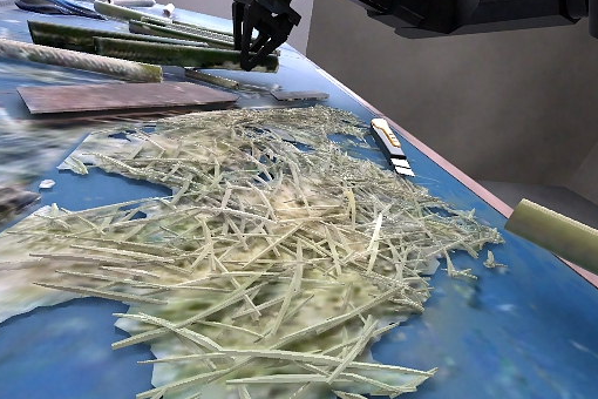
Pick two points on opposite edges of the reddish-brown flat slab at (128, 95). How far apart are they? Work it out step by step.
Actual span ≈ 19.8 cm
Edges: (23, 100), (230, 92)
Span in the image = sqrt((230 - 23)^2 + (100 - 92)^2) = 207 px
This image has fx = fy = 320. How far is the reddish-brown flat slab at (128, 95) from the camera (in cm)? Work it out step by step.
Depth = focal length * actual span / span in the image = 320 * 19.8 / 207 = 30.6 cm
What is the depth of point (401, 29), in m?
0.64
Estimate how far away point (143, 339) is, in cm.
11.9
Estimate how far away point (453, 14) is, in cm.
60.4
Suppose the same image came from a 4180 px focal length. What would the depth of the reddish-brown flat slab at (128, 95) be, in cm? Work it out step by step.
Depth = focal length * actual span / span in the image = 4180 * 19.8 / 207 = 399.8 cm
